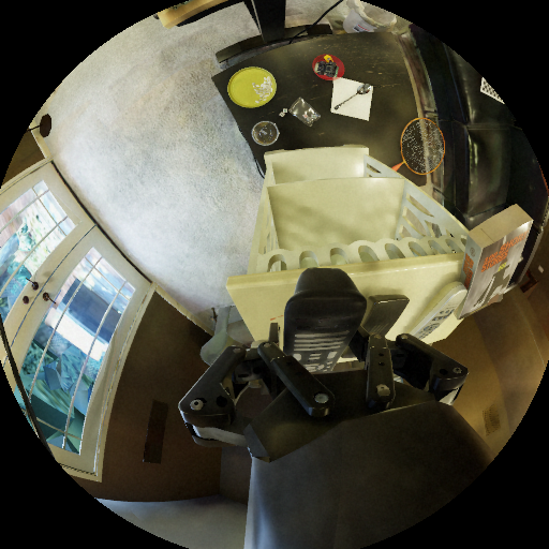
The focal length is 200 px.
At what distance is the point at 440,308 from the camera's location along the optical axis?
0.628 ft

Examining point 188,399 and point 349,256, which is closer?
point 188,399

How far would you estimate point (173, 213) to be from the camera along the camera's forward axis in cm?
133.7

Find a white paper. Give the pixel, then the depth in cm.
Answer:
(357,108), 55.2 cm

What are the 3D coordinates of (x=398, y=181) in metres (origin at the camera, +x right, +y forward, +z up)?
(0.327, 0.412, 0.245)

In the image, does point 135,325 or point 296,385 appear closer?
point 296,385

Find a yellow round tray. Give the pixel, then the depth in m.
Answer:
(237, 88), 0.515 m

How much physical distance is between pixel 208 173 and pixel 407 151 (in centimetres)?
116.6

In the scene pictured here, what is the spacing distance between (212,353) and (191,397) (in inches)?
73.53

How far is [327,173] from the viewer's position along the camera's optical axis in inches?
27.53

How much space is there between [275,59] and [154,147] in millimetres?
963

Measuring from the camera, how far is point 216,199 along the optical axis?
1.276 meters

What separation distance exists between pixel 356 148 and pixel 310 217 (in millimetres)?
414

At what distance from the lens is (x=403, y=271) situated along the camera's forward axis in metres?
0.179

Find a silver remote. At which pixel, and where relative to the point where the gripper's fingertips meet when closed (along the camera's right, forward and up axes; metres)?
[425, 327], offset (0.189, 0.060, -0.031)

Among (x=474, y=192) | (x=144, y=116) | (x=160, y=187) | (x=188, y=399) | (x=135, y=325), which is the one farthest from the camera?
(x=135, y=325)

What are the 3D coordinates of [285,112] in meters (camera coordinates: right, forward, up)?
(0.043, 0.582, 0.626)

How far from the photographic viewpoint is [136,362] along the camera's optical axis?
1.376 metres

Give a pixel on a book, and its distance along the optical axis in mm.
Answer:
(486,246), 113 mm

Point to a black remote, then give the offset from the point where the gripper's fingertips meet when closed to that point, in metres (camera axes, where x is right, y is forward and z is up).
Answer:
(316,344), offset (-0.003, -0.032, -0.003)

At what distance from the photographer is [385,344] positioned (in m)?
0.102

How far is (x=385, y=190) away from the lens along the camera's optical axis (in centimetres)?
43.5
